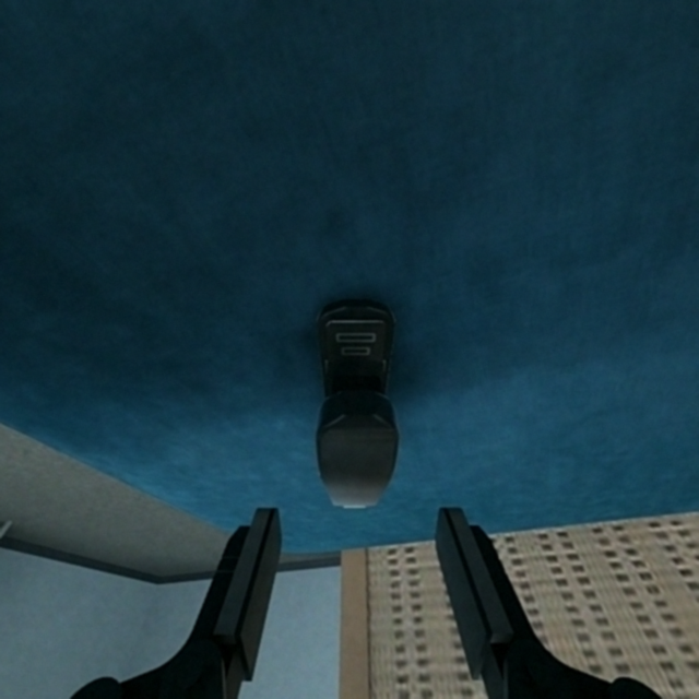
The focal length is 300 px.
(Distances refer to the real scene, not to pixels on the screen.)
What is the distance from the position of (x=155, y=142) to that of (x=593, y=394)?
21.8 centimetres

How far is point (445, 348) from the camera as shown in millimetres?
138

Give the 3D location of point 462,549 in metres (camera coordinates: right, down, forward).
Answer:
(0.034, 0.060, 0.090)

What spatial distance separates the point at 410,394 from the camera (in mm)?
161

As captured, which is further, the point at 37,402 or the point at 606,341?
the point at 37,402

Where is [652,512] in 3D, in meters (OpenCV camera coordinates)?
(0.282, 0.152, 0.278)

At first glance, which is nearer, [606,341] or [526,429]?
[606,341]

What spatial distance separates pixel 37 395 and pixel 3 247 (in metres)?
0.096

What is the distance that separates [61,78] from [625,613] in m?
0.551

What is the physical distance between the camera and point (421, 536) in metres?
0.328

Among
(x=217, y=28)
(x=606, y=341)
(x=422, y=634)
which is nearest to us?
(x=217, y=28)

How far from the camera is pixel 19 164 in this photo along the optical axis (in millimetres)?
88

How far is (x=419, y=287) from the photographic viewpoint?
116 millimetres

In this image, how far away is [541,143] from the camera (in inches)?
3.33

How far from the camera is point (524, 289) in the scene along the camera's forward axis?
0.384 feet

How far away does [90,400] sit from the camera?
165mm

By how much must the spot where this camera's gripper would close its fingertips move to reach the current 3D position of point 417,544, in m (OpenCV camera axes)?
(0.086, 0.191, 0.284)

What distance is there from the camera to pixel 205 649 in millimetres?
68

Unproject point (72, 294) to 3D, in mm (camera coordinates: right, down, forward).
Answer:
(-110, -22, 119)

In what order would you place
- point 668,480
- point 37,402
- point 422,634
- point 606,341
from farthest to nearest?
point 422,634 > point 668,480 > point 37,402 > point 606,341

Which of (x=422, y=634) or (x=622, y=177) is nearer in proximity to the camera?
(x=622, y=177)

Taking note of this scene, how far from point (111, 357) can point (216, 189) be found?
0.103 metres

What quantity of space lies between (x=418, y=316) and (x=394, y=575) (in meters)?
0.387

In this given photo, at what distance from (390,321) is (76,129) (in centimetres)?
11.1

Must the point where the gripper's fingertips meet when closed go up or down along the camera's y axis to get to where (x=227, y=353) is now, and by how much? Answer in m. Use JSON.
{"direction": "up", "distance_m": 0.063}

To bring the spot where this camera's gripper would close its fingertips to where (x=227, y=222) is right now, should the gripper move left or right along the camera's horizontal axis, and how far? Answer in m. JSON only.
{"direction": "left", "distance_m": 0.044}

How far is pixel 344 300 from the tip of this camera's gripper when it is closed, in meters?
0.085
